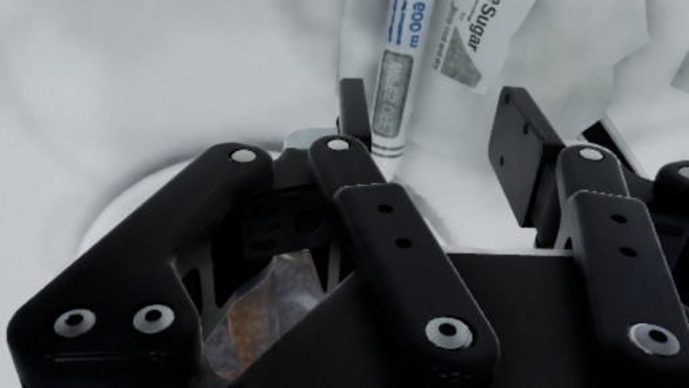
Operator: From the surface at <529, 357>, how far is the surface at <294, 267>?
A) 0.10 m B) 0.18 m C) 0.32 m
Robot: B) 0.18 m
Operator: Which sits in front relative to the camera, the surface at <413, 257> or the surface at <160, 124>?
A) the surface at <413, 257> B) the surface at <160, 124>
Robot: A) the surface at <413, 257>
Operator: depth of the surface at <455, 6>
A) 0.22 m B) 0.48 m
Robot: A) 0.22 m
